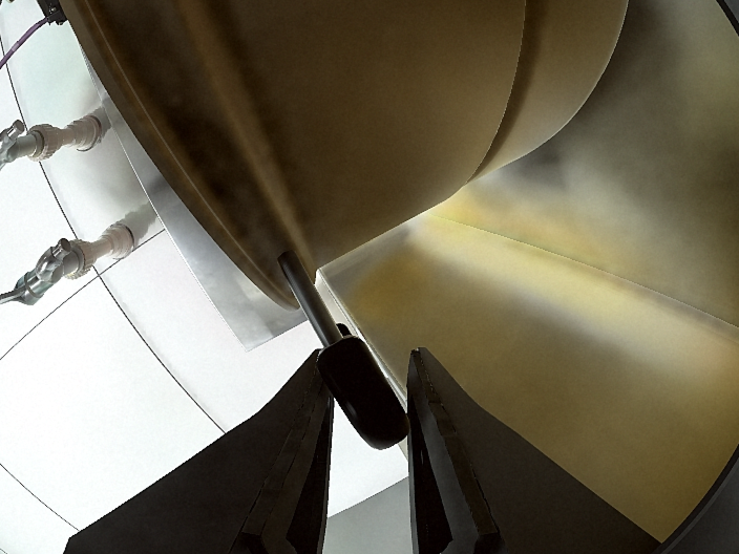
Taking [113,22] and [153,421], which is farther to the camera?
[153,421]

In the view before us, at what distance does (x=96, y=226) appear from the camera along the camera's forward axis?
36.7 centimetres

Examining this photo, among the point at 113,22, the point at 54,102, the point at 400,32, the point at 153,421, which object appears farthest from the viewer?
the point at 153,421

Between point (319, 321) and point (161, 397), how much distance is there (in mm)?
548

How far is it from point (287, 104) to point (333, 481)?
2.463ft

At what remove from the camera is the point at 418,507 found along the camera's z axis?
0.232 ft

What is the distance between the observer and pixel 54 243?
34.7 centimetres

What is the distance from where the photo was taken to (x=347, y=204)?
79mm

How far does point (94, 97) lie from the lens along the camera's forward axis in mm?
314

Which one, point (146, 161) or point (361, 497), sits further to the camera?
point (361, 497)

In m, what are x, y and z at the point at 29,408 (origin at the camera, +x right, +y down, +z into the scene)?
(-0.630, 0.247, 0.381)

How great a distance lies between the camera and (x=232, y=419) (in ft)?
1.71

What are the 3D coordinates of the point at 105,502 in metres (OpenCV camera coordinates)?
(-0.578, 0.497, 0.481)

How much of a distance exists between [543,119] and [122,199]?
1.578 feet

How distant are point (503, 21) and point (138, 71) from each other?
0.213 ft

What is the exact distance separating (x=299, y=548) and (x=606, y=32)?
16.5 centimetres

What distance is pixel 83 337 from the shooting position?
398mm

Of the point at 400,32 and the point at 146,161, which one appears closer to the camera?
the point at 400,32

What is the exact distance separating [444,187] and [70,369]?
2.035 feet

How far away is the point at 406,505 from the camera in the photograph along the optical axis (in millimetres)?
637

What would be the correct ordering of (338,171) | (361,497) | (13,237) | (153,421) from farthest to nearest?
(361,497) > (153,421) > (13,237) > (338,171)

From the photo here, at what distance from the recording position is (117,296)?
40.4cm

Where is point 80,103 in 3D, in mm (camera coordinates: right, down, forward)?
(-393, -237, 308)
